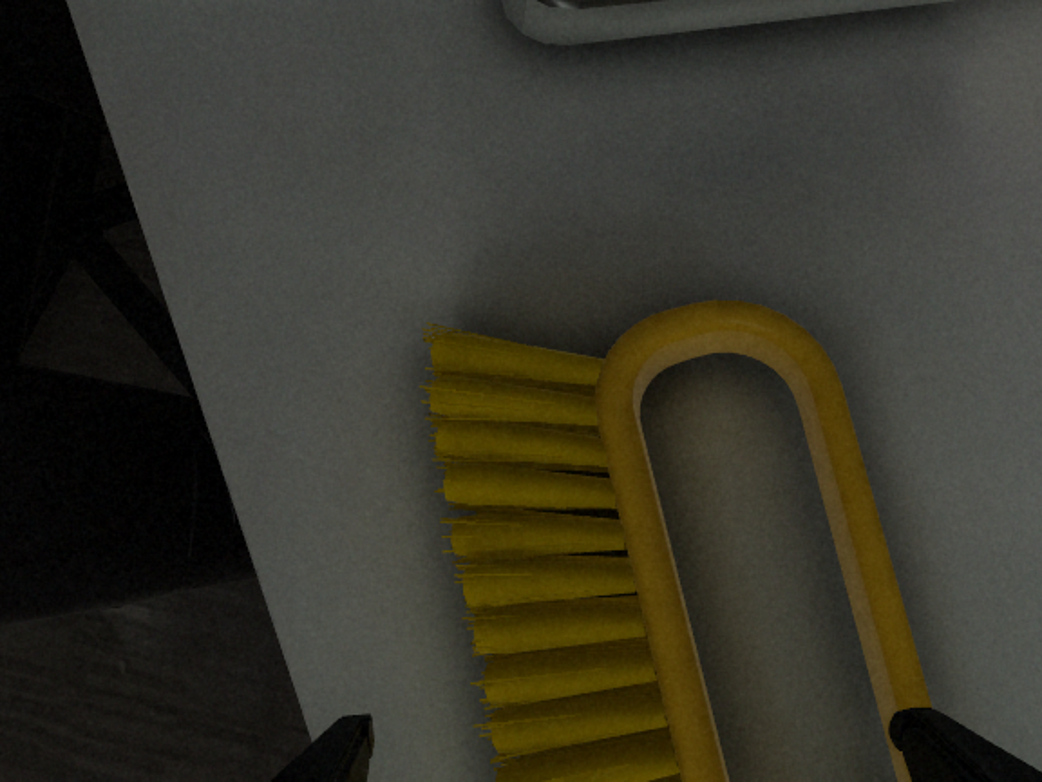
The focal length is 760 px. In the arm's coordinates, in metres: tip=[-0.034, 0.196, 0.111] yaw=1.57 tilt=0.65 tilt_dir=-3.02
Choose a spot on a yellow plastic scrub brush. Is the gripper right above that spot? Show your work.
Yellow plastic scrub brush: at (561, 665)
Spot straight below the gripper: (620, 671)
Gap right in the picture: about -0.010 m
Gap up in the picture: about 0.001 m
Picture right, in the arm's axes = (cos(yaw), sin(yaw)) = (cos(1.57), sin(1.57)) = (0.001, 1.000)
Picture up, in the arm's axes = (-sin(yaw), cos(yaw)) = (-1.000, 0.001)
Move = gap right * picture right + gap up * picture up = -0.010 * (0.001, 1.000) + 0.001 * (-1.000, 0.001) = (-0.001, -0.010) m
Goal = tip + move = (-0.034, 0.196) + (-0.001, -0.010) = (-0.035, 0.186) m
Length of the move = sqrt((-0.001)^2 + (-0.010)^2) = 0.010 m
Lined up (within 0.02 m)? 0.010 < 0.02, so yes
